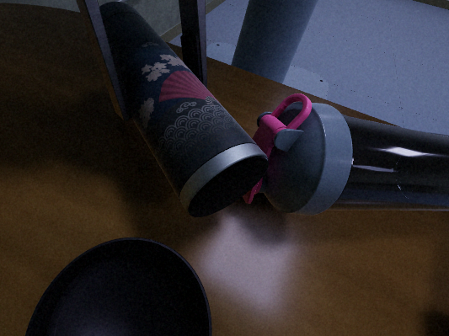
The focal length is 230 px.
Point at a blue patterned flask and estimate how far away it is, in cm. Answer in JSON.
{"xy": [216, 172], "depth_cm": 12.6}
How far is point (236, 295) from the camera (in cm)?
17.1
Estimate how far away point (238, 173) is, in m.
0.135
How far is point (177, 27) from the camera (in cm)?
163.4
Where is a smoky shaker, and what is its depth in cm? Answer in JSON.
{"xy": [416, 156], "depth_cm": 16.9}
